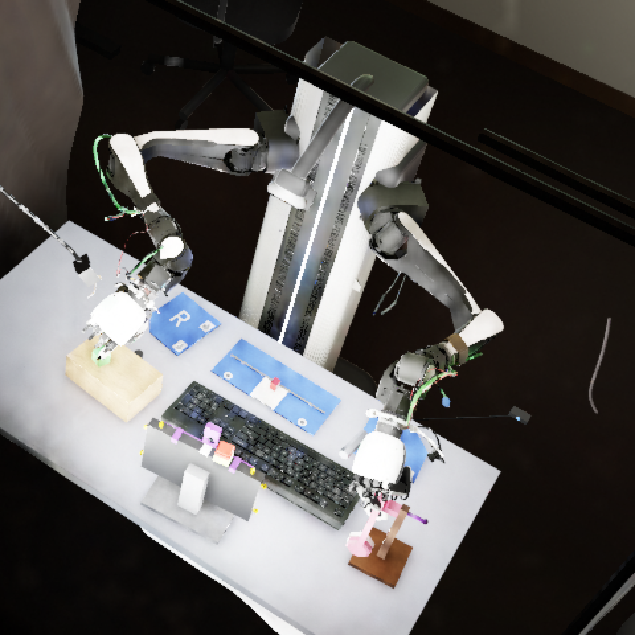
| object length the blue rectangular panel at column 258, row 364 | 0.28 meters |
| the grey metallic stand at column 195, row 495/the panel at column 185, row 330 farther from lens | the panel |
